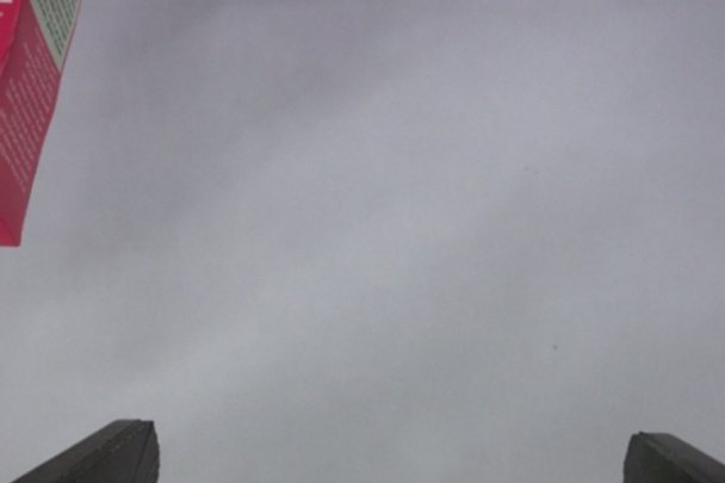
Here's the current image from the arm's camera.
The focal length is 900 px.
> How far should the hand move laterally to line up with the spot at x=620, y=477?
Right: 73 millimeters
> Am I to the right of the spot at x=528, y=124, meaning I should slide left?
Nope
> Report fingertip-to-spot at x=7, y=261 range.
210 millimeters
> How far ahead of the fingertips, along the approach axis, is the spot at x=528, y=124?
196 millimeters
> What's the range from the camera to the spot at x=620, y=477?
281 millimeters
